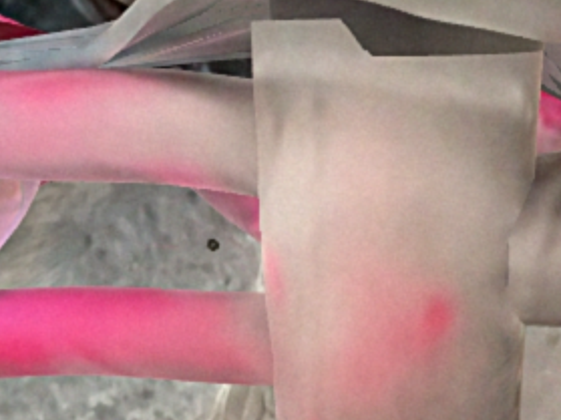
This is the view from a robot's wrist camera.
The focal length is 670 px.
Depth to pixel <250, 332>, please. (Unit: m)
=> Somewhere near 0.10 m.
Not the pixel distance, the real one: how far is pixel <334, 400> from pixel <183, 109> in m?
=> The distance is about 0.04 m.
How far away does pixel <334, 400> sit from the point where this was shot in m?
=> About 0.09 m from the camera.
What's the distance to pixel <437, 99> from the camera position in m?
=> Roughly 0.08 m.
